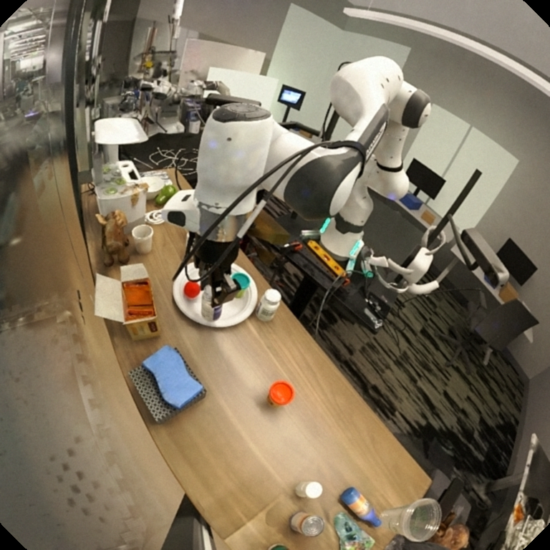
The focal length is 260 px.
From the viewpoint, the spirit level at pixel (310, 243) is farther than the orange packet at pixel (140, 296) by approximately 44.2 centimeters.
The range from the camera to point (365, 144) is 31.0 centimeters.
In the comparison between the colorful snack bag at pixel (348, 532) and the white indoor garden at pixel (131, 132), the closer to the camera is the colorful snack bag.
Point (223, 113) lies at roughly 24.2 centimeters from the camera.
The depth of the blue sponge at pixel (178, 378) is 40.3 centimeters.
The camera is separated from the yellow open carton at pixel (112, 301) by 44.8 centimeters.
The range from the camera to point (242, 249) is 203.3 centimeters.
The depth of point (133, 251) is 67.0 centimeters.
